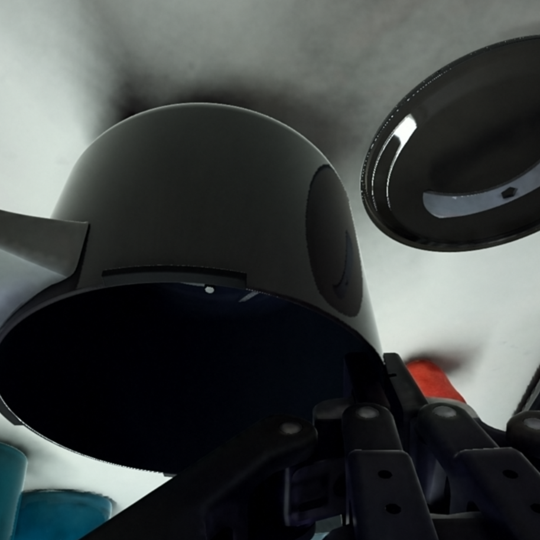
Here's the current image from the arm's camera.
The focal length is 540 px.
1. Are the camera and the black pot lid near (x=460, y=158) separated by more than 0.1 m? True or false?
True.
2. How far away does the spot at pixel (x=143, y=373) sit from the point where this was shot? Roughly is fine. Answer in a sentence.
The image puts the spot at pixel (x=143, y=373) at a depth of 0.22 m.
3. I need to know which is nearer the camera, the spot at pixel (x=271, y=367) or the spot at pixel (x=446, y=370). Answer in a sentence.
Of the spot at pixel (x=271, y=367) and the spot at pixel (x=446, y=370), nearest the camera position is the spot at pixel (x=271, y=367).
4. Compare the depth of the spot at pixel (x=109, y=195) and the spot at pixel (x=452, y=348). Which is farther? Answer in a sentence.
Checking the spot at pixel (x=109, y=195) against the spot at pixel (x=452, y=348), the farther from the camera turns out to be the spot at pixel (x=452, y=348).
